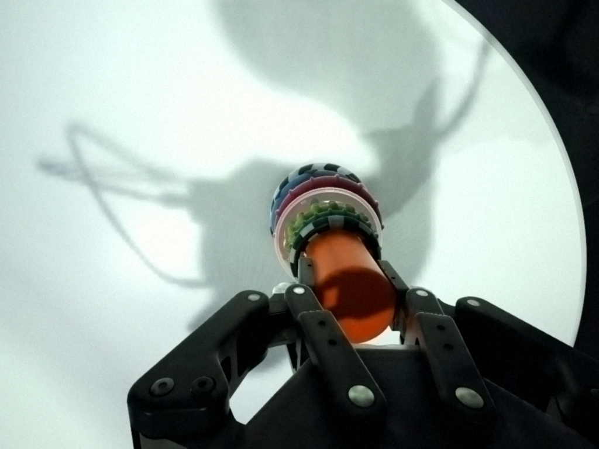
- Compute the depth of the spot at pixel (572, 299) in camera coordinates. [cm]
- It's roughly 37.4 cm from the lens.
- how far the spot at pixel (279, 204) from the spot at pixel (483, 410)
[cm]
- The distance is about 21.7 cm.
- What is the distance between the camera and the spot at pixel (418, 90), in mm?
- Estimated at 307 mm.
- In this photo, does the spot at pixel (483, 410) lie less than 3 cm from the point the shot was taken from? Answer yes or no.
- No.
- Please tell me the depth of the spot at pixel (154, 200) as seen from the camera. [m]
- It's about 0.330 m away.
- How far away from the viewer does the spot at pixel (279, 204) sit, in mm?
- Around 265 mm.
